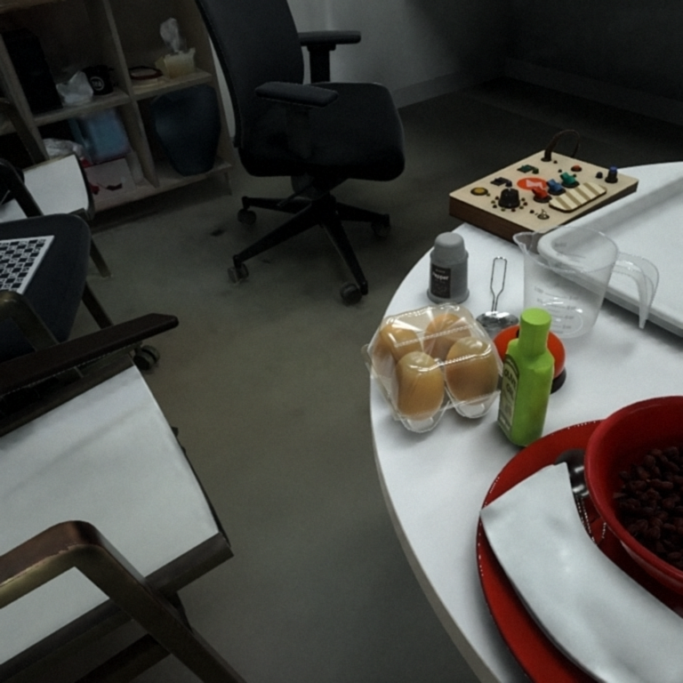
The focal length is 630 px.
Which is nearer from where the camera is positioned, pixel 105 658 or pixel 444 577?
pixel 444 577

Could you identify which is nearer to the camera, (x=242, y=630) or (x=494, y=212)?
(x=494, y=212)

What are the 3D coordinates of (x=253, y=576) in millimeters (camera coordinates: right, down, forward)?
(-177, 469, 1249)

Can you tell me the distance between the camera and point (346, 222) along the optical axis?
2.376 metres

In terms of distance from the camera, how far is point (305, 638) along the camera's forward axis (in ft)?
3.752

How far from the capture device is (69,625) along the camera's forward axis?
0.743 m

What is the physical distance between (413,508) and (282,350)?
1356 millimetres

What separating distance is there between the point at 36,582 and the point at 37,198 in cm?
148.2

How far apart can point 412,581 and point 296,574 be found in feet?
0.749

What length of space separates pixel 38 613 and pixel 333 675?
1.734ft

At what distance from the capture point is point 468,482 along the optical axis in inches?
19.02

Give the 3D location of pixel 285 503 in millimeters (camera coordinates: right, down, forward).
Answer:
(-125, 358, 1381)

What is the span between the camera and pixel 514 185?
2.651 ft

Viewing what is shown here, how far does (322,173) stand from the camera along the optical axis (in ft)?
5.960

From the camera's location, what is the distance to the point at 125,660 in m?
0.758

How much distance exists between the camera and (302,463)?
4.812ft

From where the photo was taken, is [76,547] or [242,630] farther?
[242,630]

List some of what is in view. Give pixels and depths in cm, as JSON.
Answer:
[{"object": "desk chair", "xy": [288, 118], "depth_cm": 174.9}, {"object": "guest chair", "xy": [101, 560], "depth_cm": 62.5}, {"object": "white cloth", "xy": [608, 651], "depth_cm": 34.4}, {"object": "clear measuring cup", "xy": [555, 254], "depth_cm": 62.3}]
